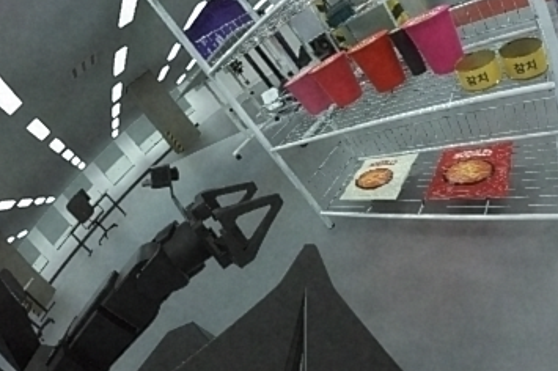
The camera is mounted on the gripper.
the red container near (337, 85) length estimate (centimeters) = 13
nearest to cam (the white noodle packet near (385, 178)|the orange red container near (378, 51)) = orange red container
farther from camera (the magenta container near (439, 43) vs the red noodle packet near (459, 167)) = red noodle packet
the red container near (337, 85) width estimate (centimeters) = 9
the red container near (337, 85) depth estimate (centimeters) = 65
